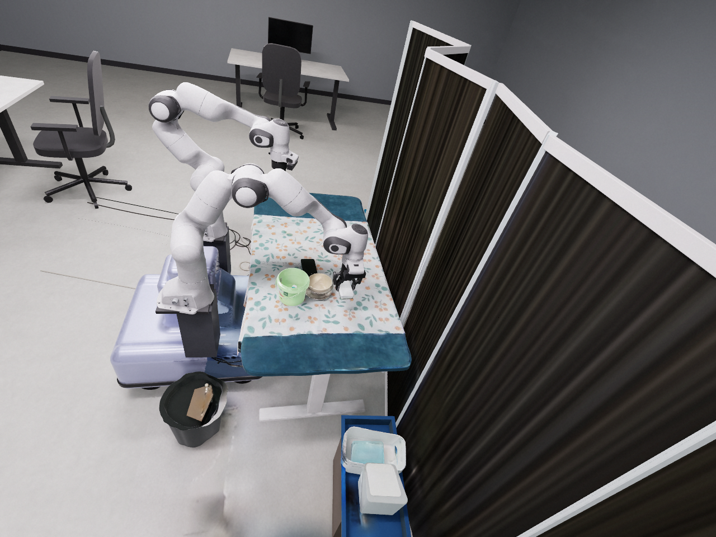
> Work out how far the white basin near 354,438 is from the green plastic bucket near 284,290. Measure in m.
0.71 m.
> Taking 3 m as the threshold, is the brown slab near 199,405 beyond it from the camera? Yes or no?
No.
> Need to know how much deeper the point at 281,411 is than the green plastic bucket near 284,290. Measure in m.
0.41 m.
> whats closer to the camera the point at 271,260 or the white basin near 354,438
The white basin near 354,438.
> How distant is the point at 485,174 from the brown slab near 199,405, in m?
1.59 m.
> What depth does the camera see the point at 221,118 at, in m?
1.58 m.
